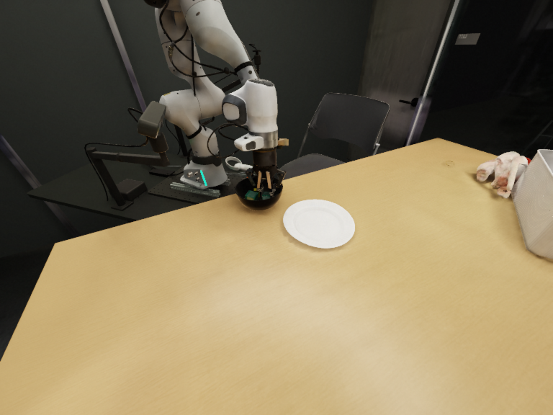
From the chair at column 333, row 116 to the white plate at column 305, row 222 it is 106 cm.
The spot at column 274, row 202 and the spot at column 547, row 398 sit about 68 cm from each other.
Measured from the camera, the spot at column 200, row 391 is 37 cm away.
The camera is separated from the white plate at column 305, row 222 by 71 cm.
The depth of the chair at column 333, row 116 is 149 cm.
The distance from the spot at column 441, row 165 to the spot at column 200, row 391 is 121 cm.
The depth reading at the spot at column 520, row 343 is 42 cm.
